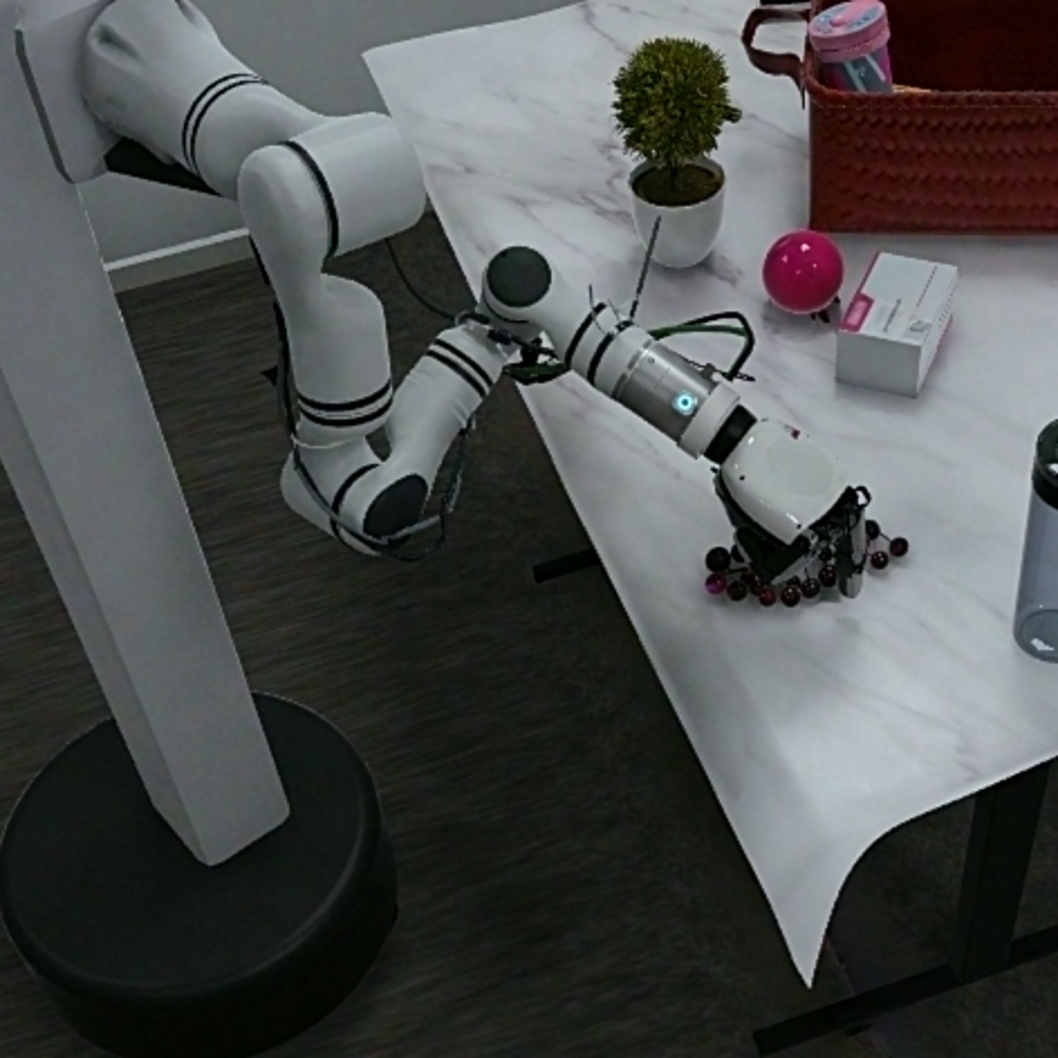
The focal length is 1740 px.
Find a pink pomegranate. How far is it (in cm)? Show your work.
Location: (803, 281)
Edge pixels: (792, 311), (818, 233)
Size in pixels = √((818 - 792)² + (311 - 233)²) = 82 px
Physical size ≈ 7.6 cm
Depth = focal length × physical size / size in pixels = 1740 × 7.6 / 82 = 161.3 cm
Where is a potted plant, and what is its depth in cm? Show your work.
Location: (680, 97)
Edge pixels: (662, 38), (705, 257)
Size in pixels = √((705 - 662)² + (257 - 38)²) = 223 px
Physical size ≈ 22.4 cm
Depth = focal length × physical size / size in pixels = 1740 × 22.4 / 223 = 174.8 cm
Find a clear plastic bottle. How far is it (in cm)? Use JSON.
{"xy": [1054, 572], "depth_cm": 132.2}
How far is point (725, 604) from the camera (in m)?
1.47
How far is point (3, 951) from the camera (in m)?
2.18
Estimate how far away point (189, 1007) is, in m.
1.88
